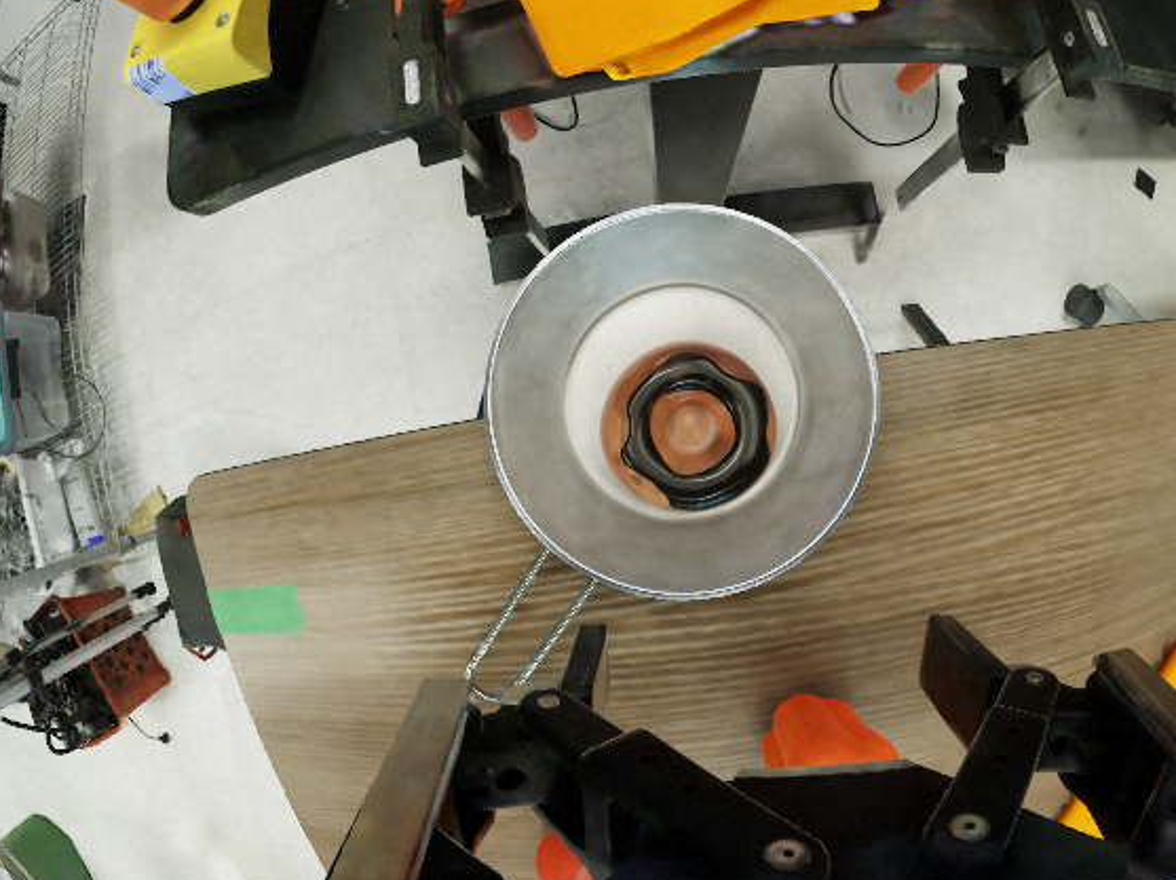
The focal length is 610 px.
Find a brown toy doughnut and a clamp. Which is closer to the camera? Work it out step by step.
Brown toy doughnut: at (668, 456), depth ≈ 19.9 cm
Clamp: at (1071, 55), depth ≈ 16.2 cm
Compare the depths: 16.2 < 19.9
Closer: clamp
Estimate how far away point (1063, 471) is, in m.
0.22
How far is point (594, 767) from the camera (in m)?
0.08
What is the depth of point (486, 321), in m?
0.93
